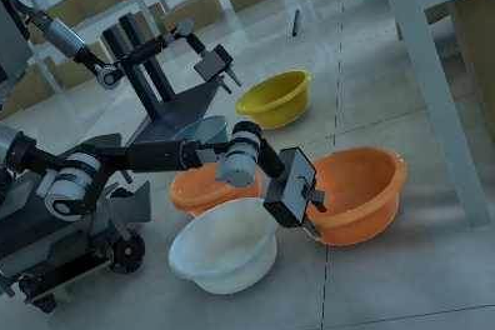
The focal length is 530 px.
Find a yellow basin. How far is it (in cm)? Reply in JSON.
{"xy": [275, 96], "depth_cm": 211.3}
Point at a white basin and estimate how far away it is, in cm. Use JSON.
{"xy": [245, 228], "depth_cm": 142.1}
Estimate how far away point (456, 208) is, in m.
1.151
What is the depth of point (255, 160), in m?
0.942
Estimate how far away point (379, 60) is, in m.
2.039
